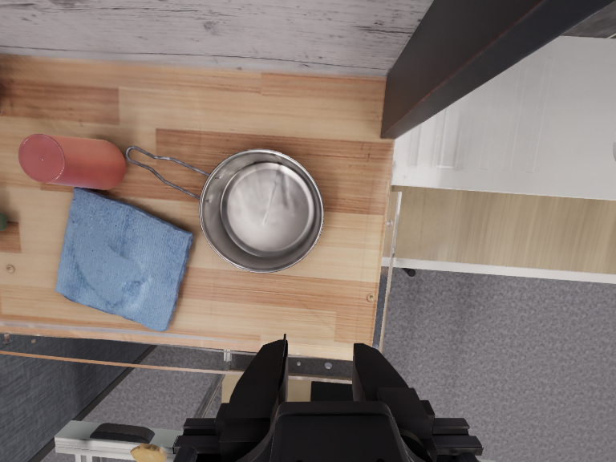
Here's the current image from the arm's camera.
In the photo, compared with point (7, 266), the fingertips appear lower.
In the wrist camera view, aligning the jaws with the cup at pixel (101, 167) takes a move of 16.7 cm to the left and 9.3 cm up.
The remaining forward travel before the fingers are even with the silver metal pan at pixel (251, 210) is 11.7 cm.
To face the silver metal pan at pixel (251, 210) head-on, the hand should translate 5.5 cm to the left and 5.6 cm up.
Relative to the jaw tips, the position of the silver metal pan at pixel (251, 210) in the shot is higher.
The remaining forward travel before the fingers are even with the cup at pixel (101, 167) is 10.1 cm.
